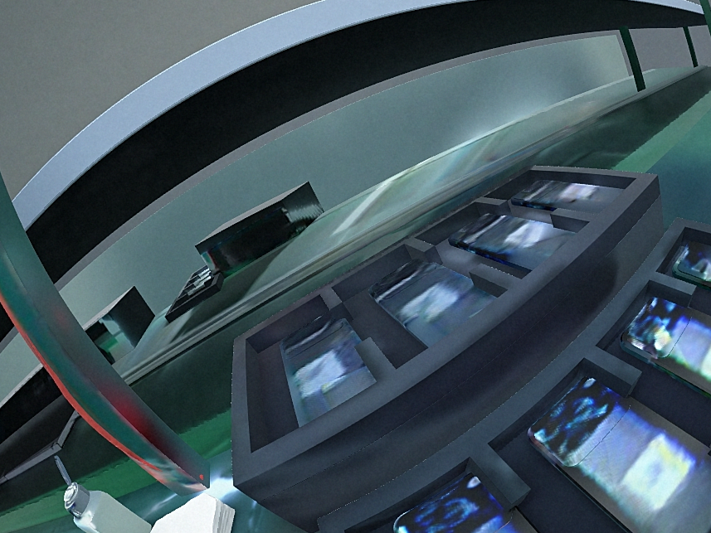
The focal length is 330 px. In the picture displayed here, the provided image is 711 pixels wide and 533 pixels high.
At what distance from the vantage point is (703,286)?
0.182 m

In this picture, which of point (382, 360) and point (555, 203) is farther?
point (555, 203)

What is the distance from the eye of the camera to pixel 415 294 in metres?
0.307

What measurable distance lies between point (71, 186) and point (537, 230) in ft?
1.577

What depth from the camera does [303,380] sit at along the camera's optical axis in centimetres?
26.6

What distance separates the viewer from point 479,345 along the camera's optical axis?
7.67 inches

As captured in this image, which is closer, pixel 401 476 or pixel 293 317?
pixel 401 476

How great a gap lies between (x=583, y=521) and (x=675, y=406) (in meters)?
0.107

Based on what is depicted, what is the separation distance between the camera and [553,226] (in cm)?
28.9

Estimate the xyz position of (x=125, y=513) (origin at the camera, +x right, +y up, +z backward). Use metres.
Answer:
(-0.256, -0.266, -0.218)

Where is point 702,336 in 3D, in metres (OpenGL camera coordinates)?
(0.278, -0.055, -0.149)

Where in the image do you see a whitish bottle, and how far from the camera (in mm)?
(109, 518), 196 mm

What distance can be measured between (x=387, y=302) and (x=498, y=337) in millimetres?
136

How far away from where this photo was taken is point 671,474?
9.7 cm

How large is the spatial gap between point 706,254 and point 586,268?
0.607 ft

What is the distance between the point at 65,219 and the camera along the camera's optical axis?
0.994 ft

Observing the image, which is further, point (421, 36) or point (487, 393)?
point (421, 36)

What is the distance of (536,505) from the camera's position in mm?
144
